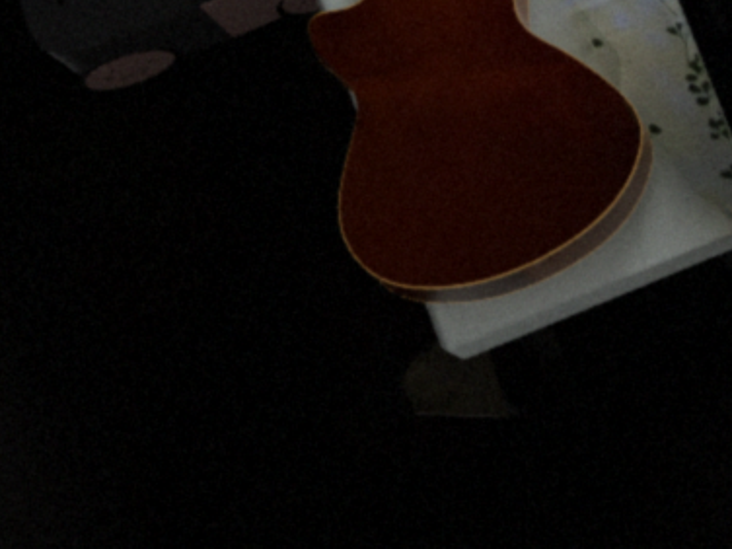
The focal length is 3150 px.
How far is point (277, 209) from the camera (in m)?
4.690
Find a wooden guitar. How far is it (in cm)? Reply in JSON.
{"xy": [458, 203], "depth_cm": 384.8}
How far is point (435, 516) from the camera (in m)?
4.535
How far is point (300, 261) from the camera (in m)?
4.663
